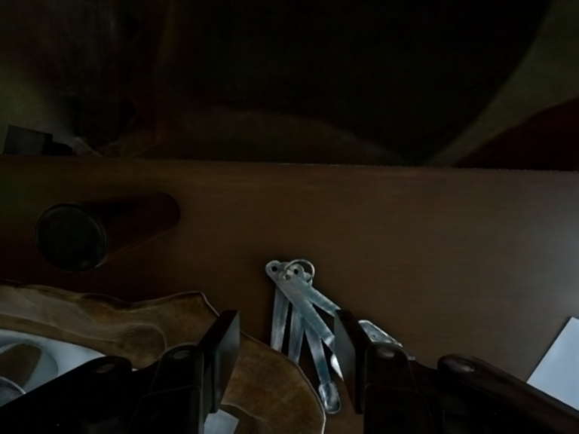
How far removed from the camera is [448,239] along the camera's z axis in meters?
0.190

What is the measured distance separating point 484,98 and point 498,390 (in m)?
0.689

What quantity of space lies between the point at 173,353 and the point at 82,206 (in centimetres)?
8.0

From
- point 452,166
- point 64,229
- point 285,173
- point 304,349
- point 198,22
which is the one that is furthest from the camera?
point 452,166

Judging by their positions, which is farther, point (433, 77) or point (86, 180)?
point (433, 77)

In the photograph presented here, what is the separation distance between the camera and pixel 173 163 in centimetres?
18.1

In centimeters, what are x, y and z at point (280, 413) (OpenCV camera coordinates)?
(-0.6, 12.3, 15.9)

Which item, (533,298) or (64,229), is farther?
(533,298)

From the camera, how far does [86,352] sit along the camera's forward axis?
0.632 ft

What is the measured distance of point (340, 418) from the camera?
0.714 ft

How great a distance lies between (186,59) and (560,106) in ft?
2.686

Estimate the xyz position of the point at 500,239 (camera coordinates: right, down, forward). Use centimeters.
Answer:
(15.9, 1.7, 19.0)

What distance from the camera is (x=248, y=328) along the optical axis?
8.00 inches

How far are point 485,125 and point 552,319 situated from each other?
511mm

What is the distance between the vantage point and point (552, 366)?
0.682ft

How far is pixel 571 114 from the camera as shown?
0.557m

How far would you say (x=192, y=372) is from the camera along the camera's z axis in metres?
0.064
